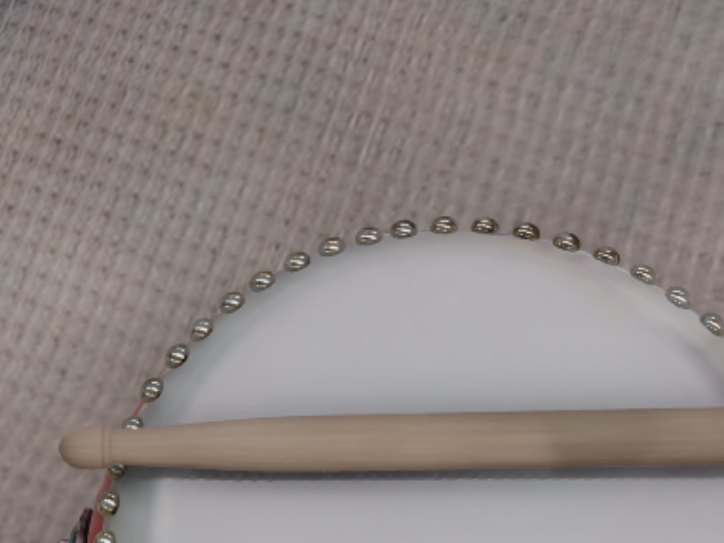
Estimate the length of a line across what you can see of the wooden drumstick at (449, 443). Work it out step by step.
Real size ~ 1.7 cm
Opposite edges: (449, 412), (450, 468)
Size in the image = sqrt((450 - 449)**2 + (468 - 412)**2) = 56 px
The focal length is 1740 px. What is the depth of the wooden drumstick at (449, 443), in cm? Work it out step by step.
Distance = focal length * real size / size in the image = 1740 * 1.7 / 56 = 52.8 cm
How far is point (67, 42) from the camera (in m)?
0.74
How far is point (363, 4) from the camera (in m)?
0.73
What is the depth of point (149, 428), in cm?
52.5
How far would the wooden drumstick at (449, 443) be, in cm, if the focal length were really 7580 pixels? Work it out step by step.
Distance = focal length * real size / size in the image = 7580 * 1.7 / 56 = 230.1 cm
